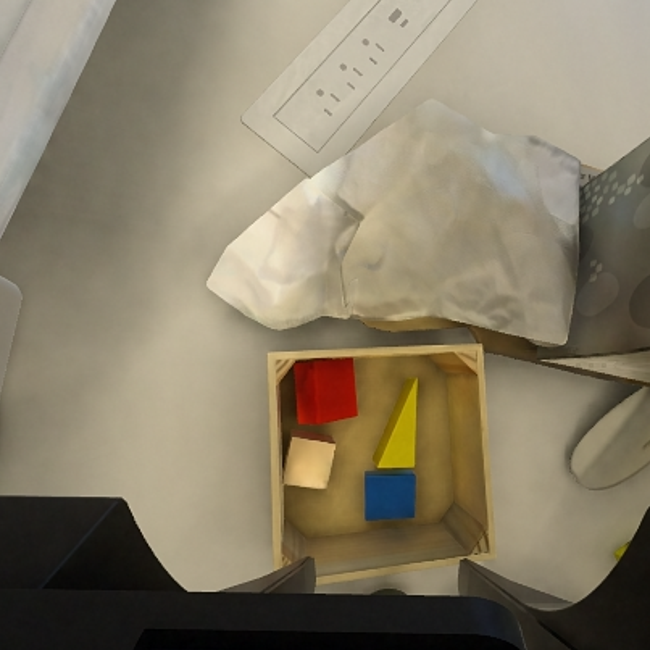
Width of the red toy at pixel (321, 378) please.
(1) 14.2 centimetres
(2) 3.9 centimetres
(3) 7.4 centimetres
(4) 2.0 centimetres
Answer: 2
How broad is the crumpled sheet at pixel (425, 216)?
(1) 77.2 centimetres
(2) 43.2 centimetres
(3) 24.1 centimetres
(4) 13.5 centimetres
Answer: 4
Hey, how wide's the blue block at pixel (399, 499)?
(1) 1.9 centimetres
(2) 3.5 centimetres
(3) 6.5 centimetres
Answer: 2
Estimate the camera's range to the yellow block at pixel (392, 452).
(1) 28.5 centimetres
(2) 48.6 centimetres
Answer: 1
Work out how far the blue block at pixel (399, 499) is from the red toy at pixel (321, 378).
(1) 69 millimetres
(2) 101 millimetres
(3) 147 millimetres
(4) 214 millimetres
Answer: 2
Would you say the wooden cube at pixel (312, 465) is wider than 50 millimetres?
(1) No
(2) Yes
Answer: 1
